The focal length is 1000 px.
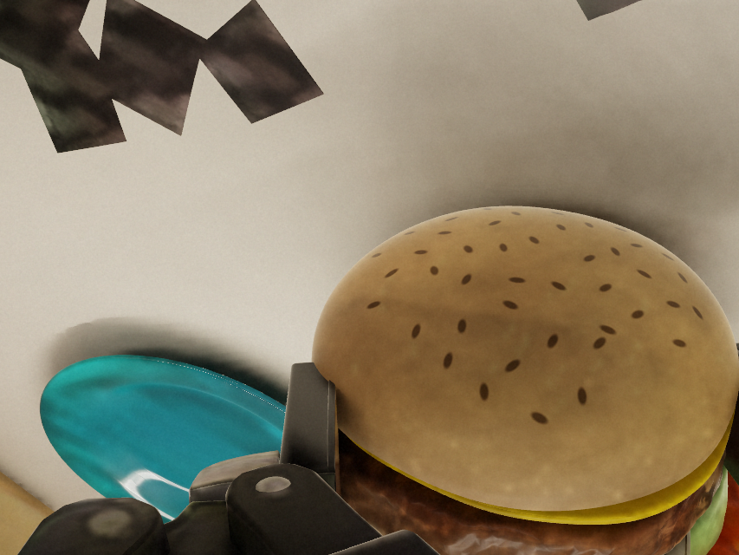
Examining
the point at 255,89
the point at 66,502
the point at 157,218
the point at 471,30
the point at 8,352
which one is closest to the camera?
the point at 471,30

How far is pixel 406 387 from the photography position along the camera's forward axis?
0.140 meters

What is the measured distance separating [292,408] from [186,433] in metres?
0.149

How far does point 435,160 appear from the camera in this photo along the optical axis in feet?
0.595

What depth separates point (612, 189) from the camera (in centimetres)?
17.4

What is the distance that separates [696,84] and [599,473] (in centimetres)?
6.2

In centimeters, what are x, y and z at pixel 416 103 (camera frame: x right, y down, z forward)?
(0.8, -3.0, 17.2)

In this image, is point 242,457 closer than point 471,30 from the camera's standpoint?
Yes

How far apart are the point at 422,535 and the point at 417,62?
7.6 cm

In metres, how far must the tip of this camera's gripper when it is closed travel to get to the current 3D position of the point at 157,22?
0.090

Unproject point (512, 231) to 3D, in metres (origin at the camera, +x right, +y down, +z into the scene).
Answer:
(0.023, -0.007, 0.157)

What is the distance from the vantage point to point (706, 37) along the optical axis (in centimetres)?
14.6

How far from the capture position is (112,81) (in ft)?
0.624

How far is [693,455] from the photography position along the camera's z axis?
139mm

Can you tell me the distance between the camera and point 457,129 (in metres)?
0.174

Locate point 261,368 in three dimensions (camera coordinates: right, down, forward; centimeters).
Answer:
(-2.8, 2.3, 25.5)

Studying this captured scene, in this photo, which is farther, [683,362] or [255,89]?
[255,89]

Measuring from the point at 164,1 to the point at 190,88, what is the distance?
0.061 feet

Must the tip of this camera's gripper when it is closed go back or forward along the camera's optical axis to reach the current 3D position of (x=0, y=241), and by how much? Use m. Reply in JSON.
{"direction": "forward", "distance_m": 0.074}

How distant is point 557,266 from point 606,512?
3.6 centimetres

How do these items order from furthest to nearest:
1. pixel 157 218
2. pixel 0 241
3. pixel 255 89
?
pixel 0 241
pixel 157 218
pixel 255 89

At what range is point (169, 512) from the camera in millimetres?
318

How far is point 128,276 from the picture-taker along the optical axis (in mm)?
240

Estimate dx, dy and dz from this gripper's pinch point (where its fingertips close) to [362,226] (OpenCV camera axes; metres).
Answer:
(-0.028, -0.030, 0.030)

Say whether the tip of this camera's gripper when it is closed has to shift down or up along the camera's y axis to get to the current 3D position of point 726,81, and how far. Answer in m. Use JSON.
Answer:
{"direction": "up", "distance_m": 0.050}

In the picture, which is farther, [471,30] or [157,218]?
[157,218]

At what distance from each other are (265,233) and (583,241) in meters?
0.080
